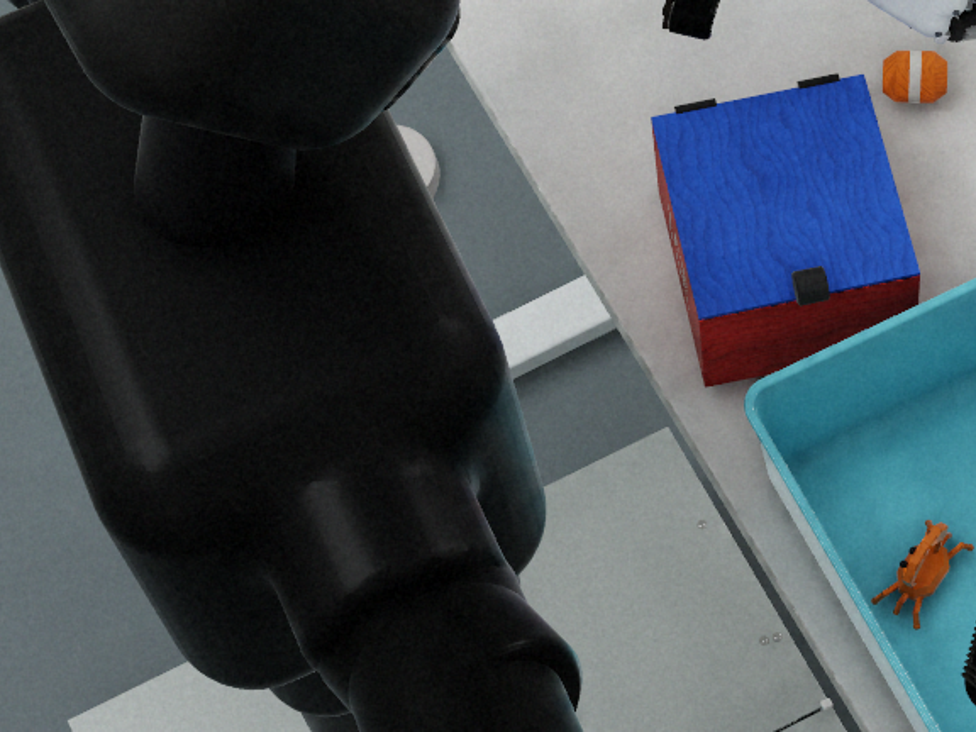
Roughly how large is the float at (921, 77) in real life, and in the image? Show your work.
Real size ≈ 3.9 cm
Edges: (882, 77), (946, 77)
Size in pixels = 946 - 882 = 64 px
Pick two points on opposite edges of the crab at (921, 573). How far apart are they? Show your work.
Real size ≈ 5.9 cm
Edges: (894, 614), (950, 532)
Size in pixels = sqrt((950 - 894)^2 + (614 - 532)^2) = 99 px
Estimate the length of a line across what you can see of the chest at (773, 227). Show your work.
Real size ≈ 13.6 cm
Edges: (672, 252), (899, 198)
Size in pixels = sqrt((899 - 672)^2 + (252 - 198)^2) = 233 px
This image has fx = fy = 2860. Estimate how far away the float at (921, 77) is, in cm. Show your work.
Depth = focal length * real size / size in pixels = 2860 * 3.9 / 64 = 174.3 cm
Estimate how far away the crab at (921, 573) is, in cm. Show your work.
Depth = focal length * real size / size in pixels = 2860 * 5.9 / 99 = 170.4 cm
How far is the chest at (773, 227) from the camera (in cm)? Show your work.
Depth = focal length * real size / size in pixels = 2860 * 13.6 / 233 = 166.9 cm
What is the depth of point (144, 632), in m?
2.473
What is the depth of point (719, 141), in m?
1.696
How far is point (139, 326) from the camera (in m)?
1.288
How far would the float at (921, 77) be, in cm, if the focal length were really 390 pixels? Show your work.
Depth = focal length * real size / size in pixels = 390 * 3.9 / 64 = 23.8 cm
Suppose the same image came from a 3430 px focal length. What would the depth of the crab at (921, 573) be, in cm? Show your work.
Depth = focal length * real size / size in pixels = 3430 * 5.9 / 99 = 204.4 cm
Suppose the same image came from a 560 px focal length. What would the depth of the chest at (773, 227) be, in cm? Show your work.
Depth = focal length * real size / size in pixels = 560 * 13.6 / 233 = 32.7 cm
